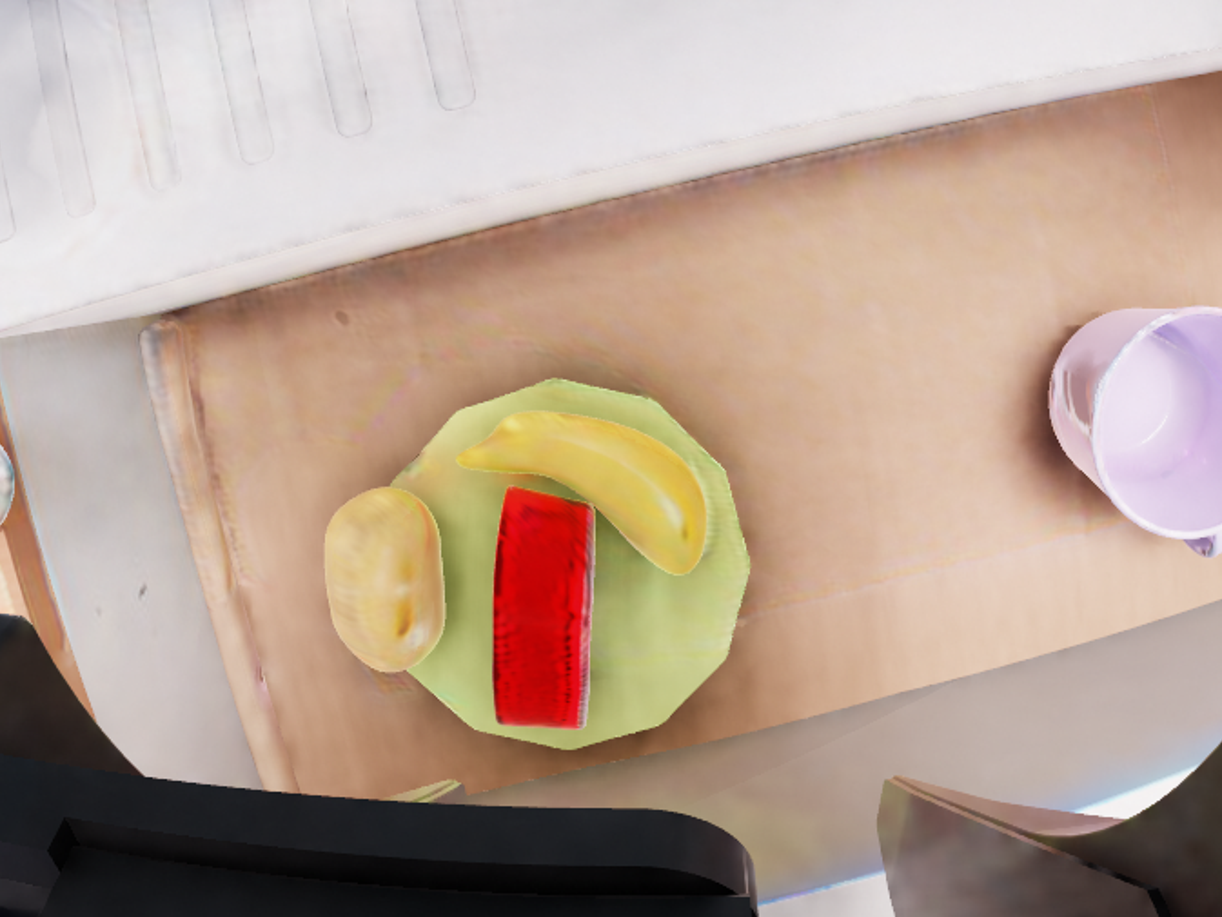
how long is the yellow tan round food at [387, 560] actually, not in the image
It comes to about 4.4 centimetres.
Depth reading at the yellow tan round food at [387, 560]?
It's roughly 23.8 centimetres from the lens.
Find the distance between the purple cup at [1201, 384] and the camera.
It's roughly 25.5 centimetres from the lens.
